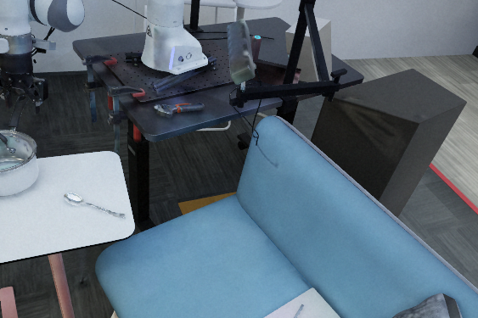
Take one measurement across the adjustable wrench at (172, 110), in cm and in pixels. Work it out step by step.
Real span ≈ 15.2 cm
Edge pixels: (153, 111), (202, 109)
Span in pixels = √((202 - 153)² + (111 - 109)²) = 49 px
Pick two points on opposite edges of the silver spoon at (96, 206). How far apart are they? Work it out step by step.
Real span ≈ 17.3 cm
Edge pixels: (63, 195), (125, 216)
Span in pixels = √((125 - 63)² + (216 - 195)²) = 65 px
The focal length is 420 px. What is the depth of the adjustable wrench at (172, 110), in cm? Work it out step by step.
Distance = focal length × real span / span in pixels = 420 × 15.2 / 49 = 130.3 cm
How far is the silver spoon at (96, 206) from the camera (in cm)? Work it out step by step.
Distance = focal length × real span / span in pixels = 420 × 17.3 / 65 = 111.8 cm
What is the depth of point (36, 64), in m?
2.56
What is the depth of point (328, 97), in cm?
98.4
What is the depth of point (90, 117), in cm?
238.2
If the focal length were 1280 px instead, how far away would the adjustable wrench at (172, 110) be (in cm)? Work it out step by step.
Distance = focal length × real span / span in pixels = 1280 × 15.2 / 49 = 397.1 cm
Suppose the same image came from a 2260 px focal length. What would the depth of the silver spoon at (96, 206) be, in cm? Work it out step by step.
Distance = focal length × real span / span in pixels = 2260 × 17.3 / 65 = 601.5 cm
